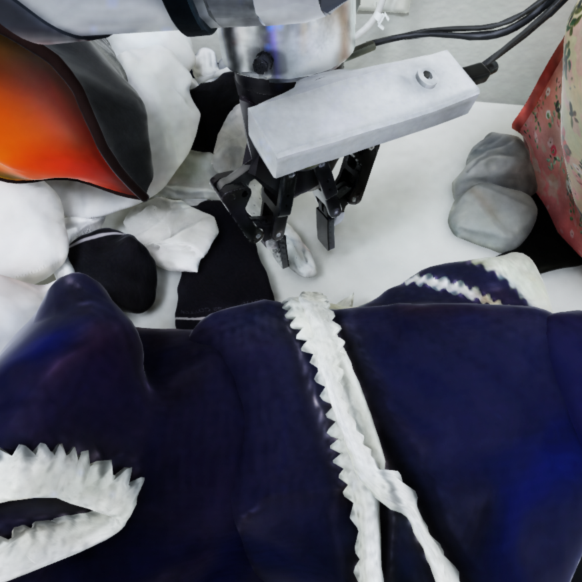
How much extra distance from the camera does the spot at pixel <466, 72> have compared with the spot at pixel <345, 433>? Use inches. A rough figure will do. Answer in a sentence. My estimate is 3 inches.
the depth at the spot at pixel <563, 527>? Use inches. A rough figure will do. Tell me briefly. Somewhere near 10 inches.
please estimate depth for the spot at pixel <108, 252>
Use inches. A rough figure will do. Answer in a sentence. The depth is 17 inches.
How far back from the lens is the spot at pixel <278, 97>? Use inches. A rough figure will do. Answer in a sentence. The spot at pixel <278, 97> sits about 11 inches away.
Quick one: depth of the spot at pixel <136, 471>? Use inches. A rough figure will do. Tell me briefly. Somewhere near 10 inches.
